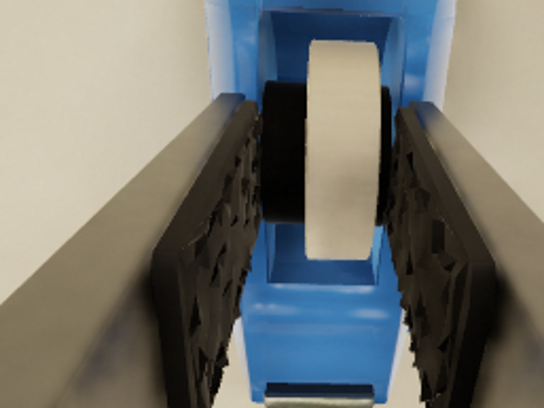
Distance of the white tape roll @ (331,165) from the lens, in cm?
8.3 centimetres.
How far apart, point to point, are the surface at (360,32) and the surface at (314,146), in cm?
~4.1 centimetres
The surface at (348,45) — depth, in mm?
The surface at (348,45) sits about 92 millimetres away.
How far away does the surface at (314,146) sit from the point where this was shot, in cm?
8.3 centimetres or so.
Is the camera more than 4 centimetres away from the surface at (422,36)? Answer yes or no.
yes
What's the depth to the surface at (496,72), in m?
0.127 metres.
